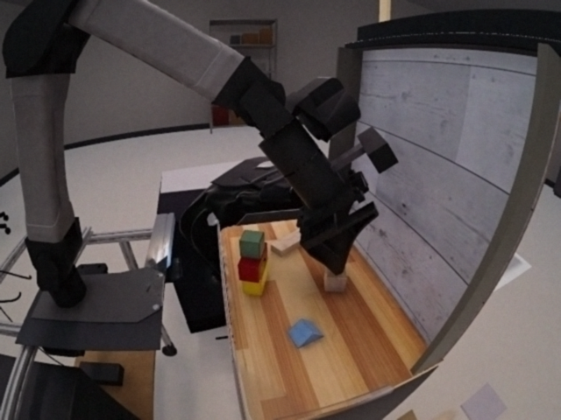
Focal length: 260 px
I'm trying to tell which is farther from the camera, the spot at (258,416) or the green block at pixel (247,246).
green block at pixel (247,246)

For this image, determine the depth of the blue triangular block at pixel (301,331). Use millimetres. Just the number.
304

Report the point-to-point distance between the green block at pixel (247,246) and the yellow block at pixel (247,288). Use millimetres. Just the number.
69

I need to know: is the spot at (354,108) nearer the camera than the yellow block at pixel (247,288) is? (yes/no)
yes

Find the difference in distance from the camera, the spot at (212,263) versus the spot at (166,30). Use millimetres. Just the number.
547

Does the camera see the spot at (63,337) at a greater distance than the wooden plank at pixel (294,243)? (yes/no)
no

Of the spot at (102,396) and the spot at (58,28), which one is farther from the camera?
spot at (102,396)

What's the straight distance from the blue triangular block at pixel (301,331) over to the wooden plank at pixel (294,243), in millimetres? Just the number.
187

